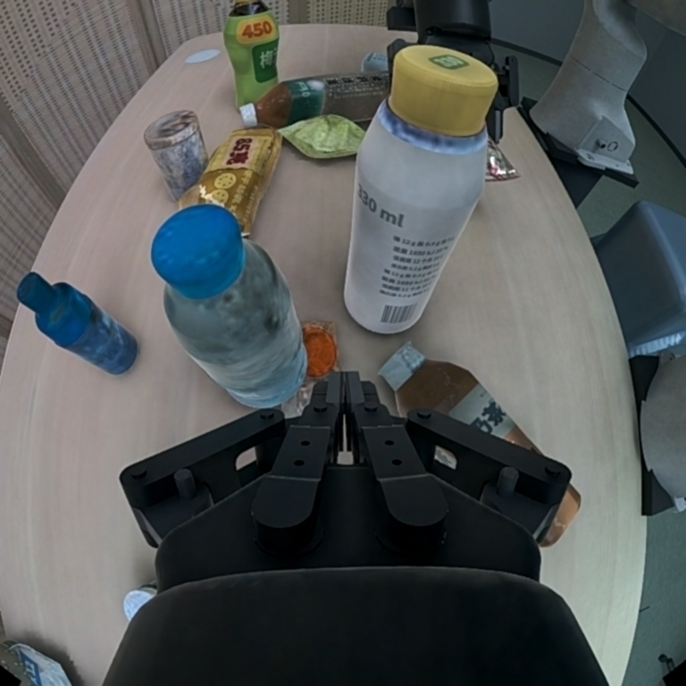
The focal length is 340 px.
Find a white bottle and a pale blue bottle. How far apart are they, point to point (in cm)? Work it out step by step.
White bottle: pixel (389, 244), depth: about 16.5 cm
Pale blue bottle: pixel (221, 339), depth: about 13.2 cm
Difference across the image: about 8.8 cm
Depth difference = 16.5 - 13.2 = 3.3 cm
Distance = sqrt(difference across the image^2 + depth difference^2) = sqrt(8.8^2 + 3.3^2) = 9.4 cm
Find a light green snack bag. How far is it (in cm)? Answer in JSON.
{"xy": [322, 145], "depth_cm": 31.8}
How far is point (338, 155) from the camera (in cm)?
34.3
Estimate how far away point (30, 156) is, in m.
0.635
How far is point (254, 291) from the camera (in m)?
0.131
